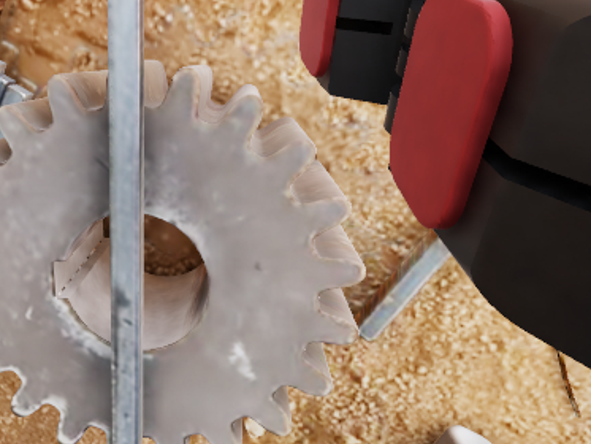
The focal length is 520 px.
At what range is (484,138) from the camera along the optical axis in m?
0.077

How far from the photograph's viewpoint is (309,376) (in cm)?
22.5

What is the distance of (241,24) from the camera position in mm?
252

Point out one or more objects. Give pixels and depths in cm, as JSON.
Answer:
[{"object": "grey steel gear", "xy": [244, 325], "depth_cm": 21.5}]

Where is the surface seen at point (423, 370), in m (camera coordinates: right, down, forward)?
(0.058, 0.077, 0.318)

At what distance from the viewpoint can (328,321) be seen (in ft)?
0.715

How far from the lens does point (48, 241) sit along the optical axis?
0.196 m

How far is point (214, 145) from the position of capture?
19.2 centimetres

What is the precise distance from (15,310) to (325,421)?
7.58 inches

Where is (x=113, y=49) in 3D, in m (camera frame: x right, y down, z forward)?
(-0.065, -0.061, 0.166)

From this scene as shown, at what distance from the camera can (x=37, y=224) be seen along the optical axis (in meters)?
0.193

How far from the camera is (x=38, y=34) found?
0.793 feet
